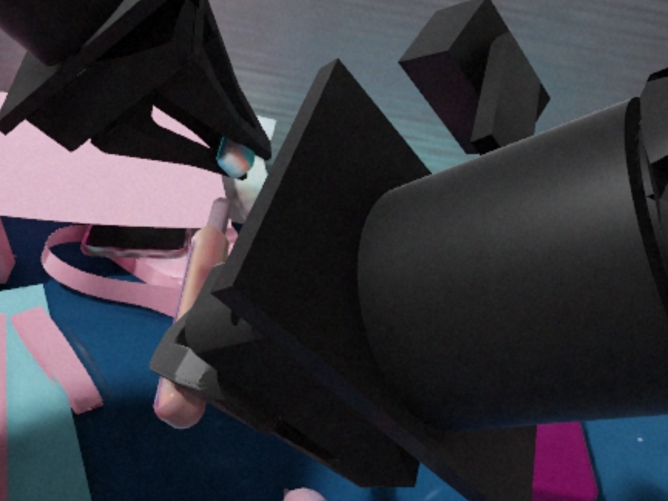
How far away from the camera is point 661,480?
401mm

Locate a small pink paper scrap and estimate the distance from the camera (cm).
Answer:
(70, 376), 38.9 cm

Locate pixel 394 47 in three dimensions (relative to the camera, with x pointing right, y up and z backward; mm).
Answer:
(52, 176, -537)

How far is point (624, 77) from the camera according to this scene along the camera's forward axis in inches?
21.09

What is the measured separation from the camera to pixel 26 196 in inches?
17.24

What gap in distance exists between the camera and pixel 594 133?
10.3 centimetres

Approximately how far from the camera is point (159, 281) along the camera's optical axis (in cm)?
46.3

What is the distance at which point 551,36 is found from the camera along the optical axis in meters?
0.520

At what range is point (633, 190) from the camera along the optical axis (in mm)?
94

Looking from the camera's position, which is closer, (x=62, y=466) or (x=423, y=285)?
(x=423, y=285)

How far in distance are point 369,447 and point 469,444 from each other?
0.023 meters

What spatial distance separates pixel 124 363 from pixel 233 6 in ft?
1.005

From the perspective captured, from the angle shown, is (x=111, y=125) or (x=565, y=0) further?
(x=565, y=0)

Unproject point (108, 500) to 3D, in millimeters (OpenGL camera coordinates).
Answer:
(-120, -133, -337)

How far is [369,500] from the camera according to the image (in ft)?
1.180

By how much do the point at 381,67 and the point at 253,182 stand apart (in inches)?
5.97

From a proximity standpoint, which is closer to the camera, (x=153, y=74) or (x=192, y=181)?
(x=153, y=74)

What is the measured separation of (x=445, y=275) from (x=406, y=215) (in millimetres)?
17
